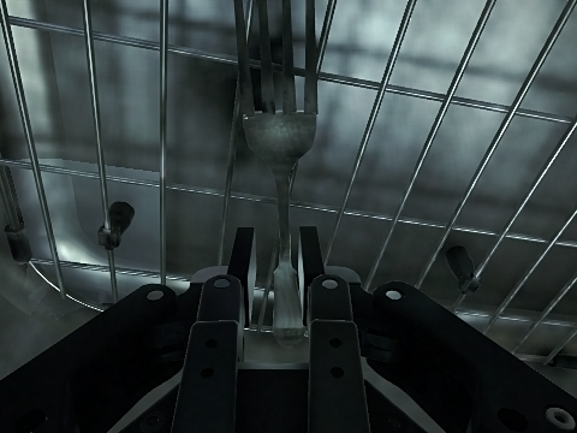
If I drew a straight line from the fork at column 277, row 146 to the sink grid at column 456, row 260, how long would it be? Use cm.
About 13.0 cm.
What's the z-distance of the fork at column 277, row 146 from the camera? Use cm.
17.0 cm, roughly.
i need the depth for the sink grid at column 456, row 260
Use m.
It's about 0.235 m away.
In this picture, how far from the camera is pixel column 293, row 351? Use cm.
Around 25.8 cm.
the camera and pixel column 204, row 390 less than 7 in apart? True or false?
True.
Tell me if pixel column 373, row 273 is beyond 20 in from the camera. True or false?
False.
